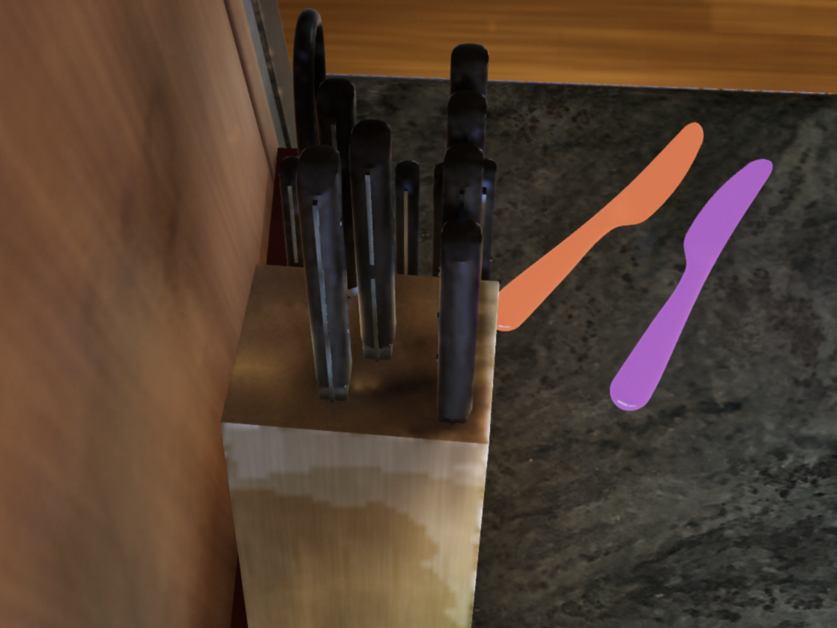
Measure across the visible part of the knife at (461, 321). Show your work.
Physical span ≈ 1.4 cm
Endpoints: (437, 320), (477, 322)
Span in pixels = √((477 − 437)² + (322 − 320)²) = 40 px
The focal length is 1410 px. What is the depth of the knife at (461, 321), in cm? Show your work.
Distance from the camera = focal length × physical span / span in pixels = 1410 × 1.4 / 40 = 49.3 cm
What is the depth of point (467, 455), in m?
0.566
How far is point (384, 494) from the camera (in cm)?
59.3
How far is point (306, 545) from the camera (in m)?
0.629
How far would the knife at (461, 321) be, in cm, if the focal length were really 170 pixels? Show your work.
Distance from the camera = focal length × physical span / span in pixels = 170 × 1.4 / 40 = 5.9 cm
